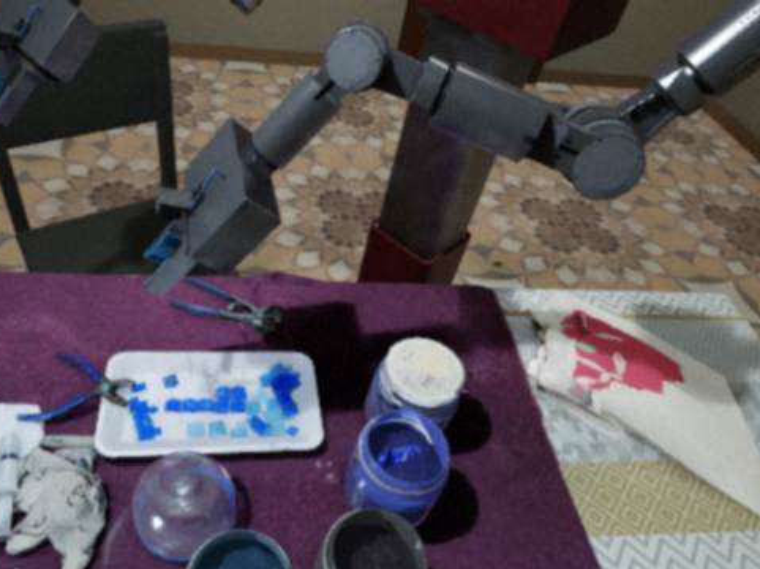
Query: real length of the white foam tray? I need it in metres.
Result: 0.282
